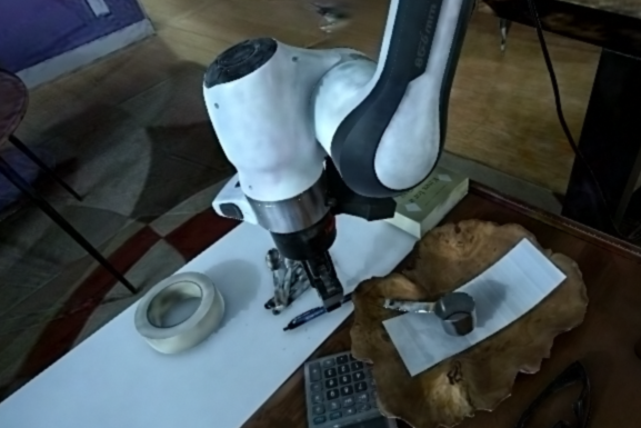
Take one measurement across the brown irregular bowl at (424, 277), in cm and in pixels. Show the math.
Real size ≈ 21.8 cm
Opposite edges: (412, 250), (513, 383)
Size in the image = √((513 - 412)² + (383 - 250)²) = 167 px
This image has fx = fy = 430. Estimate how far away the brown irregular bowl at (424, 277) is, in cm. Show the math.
Depth = focal length · real size / size in the image = 430 · 21.8 / 167 = 56.1 cm
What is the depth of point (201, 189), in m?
1.528
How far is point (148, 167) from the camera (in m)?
1.671
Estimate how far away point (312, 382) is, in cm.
53.4
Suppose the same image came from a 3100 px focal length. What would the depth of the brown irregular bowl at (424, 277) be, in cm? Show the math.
Depth = focal length · real size / size in the image = 3100 · 21.8 / 167 = 404.7 cm
